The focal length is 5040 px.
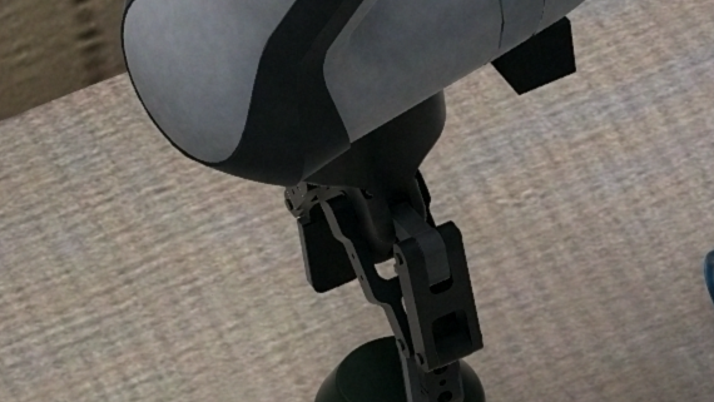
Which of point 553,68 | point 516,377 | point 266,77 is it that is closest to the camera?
point 266,77

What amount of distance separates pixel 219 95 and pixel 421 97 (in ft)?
0.27

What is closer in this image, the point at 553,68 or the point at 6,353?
the point at 553,68

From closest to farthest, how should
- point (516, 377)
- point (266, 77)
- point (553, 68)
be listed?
point (266, 77) → point (553, 68) → point (516, 377)

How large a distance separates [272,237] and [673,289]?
0.602ft

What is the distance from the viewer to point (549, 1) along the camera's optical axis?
1781mm

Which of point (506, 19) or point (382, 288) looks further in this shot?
point (382, 288)

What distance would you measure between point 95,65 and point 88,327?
327 mm

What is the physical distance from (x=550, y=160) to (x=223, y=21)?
1.776 feet

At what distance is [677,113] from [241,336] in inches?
9.04

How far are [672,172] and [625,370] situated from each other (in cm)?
12.8

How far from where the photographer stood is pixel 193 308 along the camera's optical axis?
2.19 meters

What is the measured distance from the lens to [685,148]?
2229mm

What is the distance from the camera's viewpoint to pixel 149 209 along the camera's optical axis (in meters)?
2.24

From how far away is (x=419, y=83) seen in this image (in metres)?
1.76

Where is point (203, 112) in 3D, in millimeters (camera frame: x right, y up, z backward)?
(-53, 31, -1736)

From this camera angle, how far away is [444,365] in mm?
1942

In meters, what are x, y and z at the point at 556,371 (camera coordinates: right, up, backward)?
(0.085, -0.072, -2.130)

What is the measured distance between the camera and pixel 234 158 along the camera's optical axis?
68.70 inches

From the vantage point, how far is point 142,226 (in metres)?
2.23

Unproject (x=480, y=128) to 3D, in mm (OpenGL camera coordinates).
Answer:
(55, 33, -2257)

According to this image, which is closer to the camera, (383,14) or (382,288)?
(383,14)

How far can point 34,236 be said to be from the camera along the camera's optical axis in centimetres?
223.7
